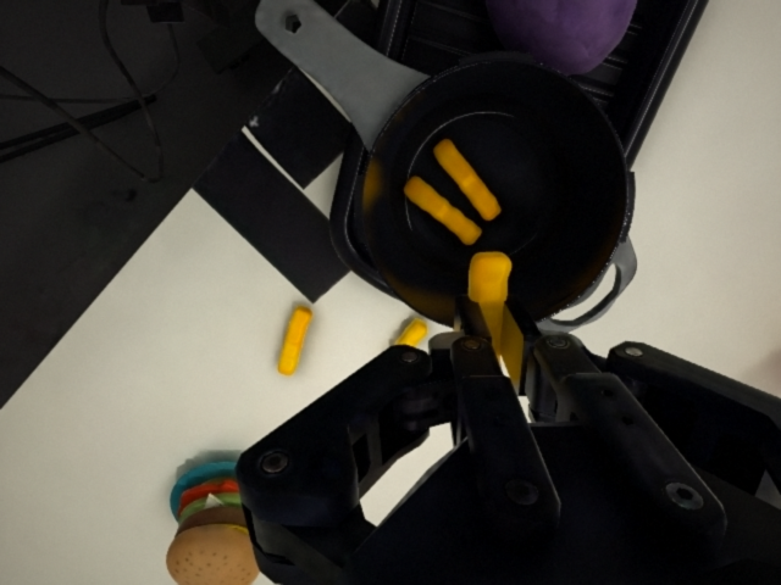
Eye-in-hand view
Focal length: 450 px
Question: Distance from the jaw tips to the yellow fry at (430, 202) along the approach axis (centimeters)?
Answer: 10.8 centimeters

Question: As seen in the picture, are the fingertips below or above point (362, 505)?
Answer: above

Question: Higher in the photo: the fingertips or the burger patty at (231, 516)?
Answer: the fingertips

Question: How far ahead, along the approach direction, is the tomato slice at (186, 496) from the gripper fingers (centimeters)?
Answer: 9.7 centimeters

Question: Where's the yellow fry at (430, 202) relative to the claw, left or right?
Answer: left

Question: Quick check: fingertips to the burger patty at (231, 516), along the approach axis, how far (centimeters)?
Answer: 8.0 centimeters

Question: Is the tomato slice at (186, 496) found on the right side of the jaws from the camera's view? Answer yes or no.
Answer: no

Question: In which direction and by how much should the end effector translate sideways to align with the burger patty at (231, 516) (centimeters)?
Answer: left by 15.2 centimeters

